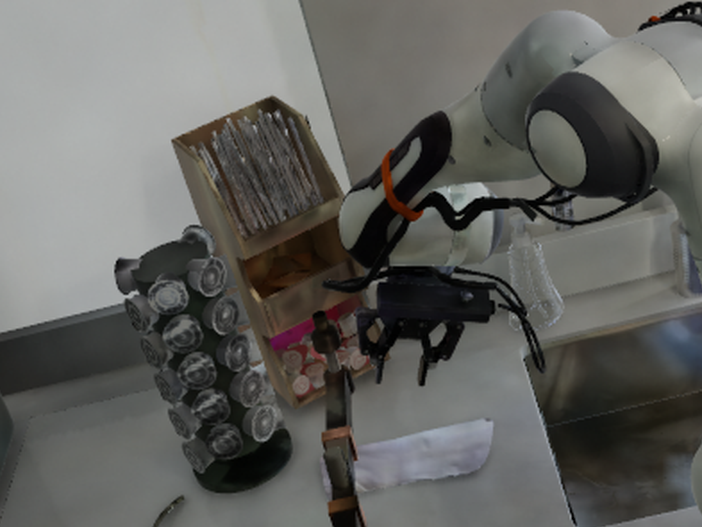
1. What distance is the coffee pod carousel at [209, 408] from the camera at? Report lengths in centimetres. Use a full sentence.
The picture puts the coffee pod carousel at [209, 408] at a depth of 164 cm.
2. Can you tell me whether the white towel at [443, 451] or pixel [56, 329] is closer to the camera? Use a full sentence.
Out of the white towel at [443, 451] and pixel [56, 329], closest to the camera is the white towel at [443, 451].
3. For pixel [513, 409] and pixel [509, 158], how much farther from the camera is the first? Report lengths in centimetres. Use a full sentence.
How much farther pixel [513, 409] is than pixel [509, 158] from the camera: 54 cm.
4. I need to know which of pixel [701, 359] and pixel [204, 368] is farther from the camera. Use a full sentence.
Ranking pixel [701, 359] and pixel [204, 368] by depth, the farther comes out as pixel [701, 359].
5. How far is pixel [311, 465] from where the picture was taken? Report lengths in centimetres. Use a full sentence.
Pixel [311, 465] has a depth from the camera of 172 cm.
